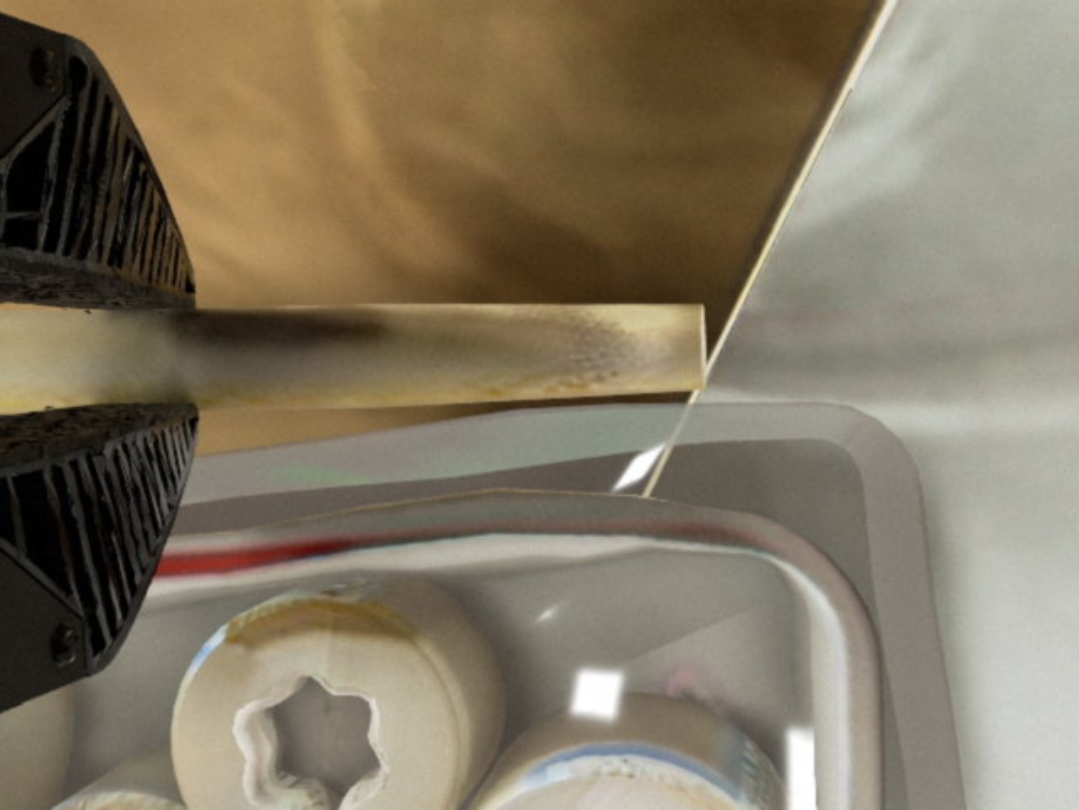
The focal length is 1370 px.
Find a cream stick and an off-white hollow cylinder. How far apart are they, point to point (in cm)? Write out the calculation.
Cream stick: at (373, 355), depth ≈ 18.5 cm
Off-white hollow cylinder: at (221, 753), depth ≈ 24.9 cm
Offset in the image plane ≈ 8.1 cm
Depth offset = 24.9 - 18.5 = 6.4 cm
Distance = √(offset in the image plane² + depth offset²) = √(8.1² + 6.4²) = 10.3 cm
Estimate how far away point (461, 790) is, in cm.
25.0
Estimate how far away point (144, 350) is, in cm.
18.8
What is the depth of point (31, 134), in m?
0.14
